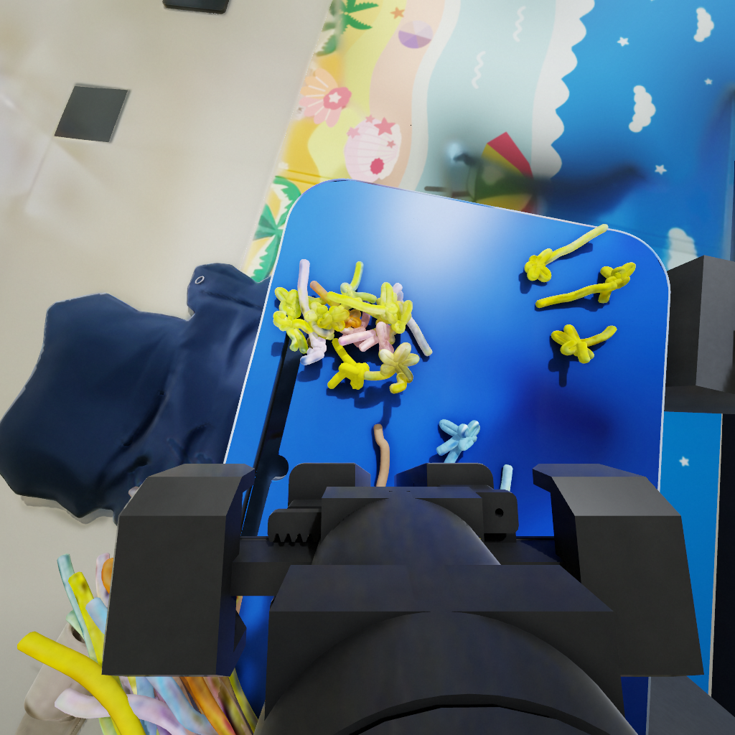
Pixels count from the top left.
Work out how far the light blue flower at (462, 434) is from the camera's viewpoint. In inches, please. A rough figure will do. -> Depth: 8 inches.
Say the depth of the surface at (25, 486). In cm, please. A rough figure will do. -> The depth is 44 centimeters.
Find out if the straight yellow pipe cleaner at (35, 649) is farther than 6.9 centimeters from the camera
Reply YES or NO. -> YES
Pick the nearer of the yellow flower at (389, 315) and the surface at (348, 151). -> The yellow flower at (389, 315), by the look of it.
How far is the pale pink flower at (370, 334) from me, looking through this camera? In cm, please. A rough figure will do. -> Looks like 23 centimeters.
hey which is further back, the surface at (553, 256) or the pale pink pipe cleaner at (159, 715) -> The surface at (553, 256).
